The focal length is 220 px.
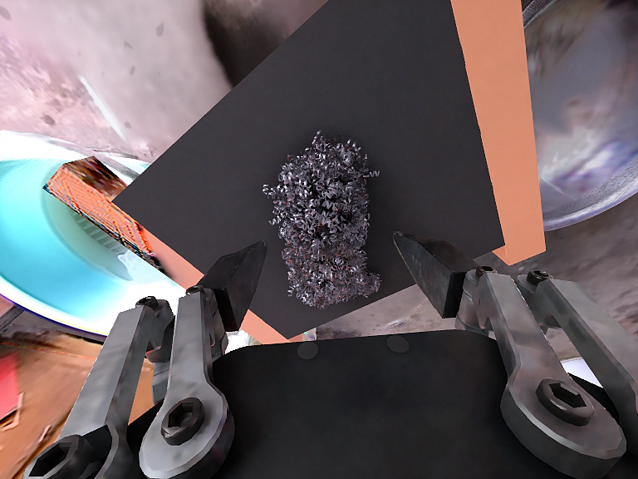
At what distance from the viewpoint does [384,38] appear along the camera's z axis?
0.339 feet

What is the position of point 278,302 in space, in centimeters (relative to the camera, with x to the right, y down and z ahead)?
(-3.7, 5.8, 20.0)

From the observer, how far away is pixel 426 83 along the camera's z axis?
0.372ft

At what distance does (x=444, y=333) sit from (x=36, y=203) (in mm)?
645

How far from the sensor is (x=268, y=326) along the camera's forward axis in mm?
219

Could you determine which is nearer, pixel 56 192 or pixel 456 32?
pixel 456 32

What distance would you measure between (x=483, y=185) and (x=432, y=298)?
102 millimetres

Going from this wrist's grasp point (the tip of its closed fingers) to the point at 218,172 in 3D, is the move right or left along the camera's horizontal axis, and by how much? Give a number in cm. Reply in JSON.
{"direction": "left", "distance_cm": 6.9}

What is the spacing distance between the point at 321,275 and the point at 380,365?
9.1cm

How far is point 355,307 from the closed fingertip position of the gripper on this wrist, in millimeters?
98

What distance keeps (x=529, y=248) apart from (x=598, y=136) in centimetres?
48.0

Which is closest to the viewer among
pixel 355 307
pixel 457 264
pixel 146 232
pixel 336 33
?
pixel 457 264

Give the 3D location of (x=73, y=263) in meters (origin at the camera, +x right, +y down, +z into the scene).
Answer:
(-0.525, 0.051, 0.464)

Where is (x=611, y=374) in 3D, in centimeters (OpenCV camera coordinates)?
(4.7, 2.2, 3.5)

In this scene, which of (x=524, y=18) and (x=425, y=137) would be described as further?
(x=524, y=18)

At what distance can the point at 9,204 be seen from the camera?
36.1 cm

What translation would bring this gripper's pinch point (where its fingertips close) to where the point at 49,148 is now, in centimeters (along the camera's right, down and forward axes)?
(-32.7, -10.7, 11.9)

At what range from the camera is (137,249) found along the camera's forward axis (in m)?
0.165

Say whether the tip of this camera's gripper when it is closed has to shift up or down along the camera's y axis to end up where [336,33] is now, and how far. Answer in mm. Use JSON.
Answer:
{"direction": "up", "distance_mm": 95}

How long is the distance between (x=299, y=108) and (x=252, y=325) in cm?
19.4

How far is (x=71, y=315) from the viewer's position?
441 mm

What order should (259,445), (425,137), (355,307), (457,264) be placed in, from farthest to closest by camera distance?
1. (355,307)
2. (425,137)
3. (457,264)
4. (259,445)

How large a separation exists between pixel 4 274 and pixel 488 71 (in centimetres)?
71.2

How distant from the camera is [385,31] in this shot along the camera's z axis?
0.335ft

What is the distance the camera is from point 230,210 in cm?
15.0

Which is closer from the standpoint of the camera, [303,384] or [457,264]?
[303,384]

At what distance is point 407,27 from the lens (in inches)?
4.00
